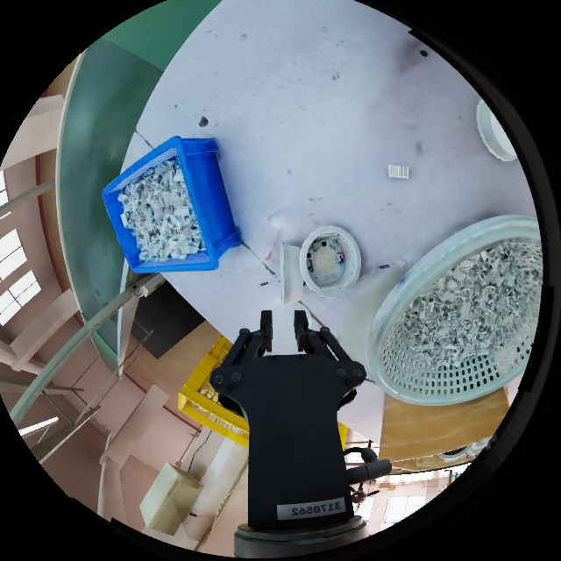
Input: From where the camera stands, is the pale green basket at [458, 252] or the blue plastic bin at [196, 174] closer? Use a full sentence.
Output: Between the blue plastic bin at [196, 174] and the pale green basket at [458, 252], the nearer to the camera turns out to be the pale green basket.
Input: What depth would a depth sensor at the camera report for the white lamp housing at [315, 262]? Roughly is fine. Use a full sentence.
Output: The white lamp housing at [315, 262] appears at a camera distance of 22 cm.
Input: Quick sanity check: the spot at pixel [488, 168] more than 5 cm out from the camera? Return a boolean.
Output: true
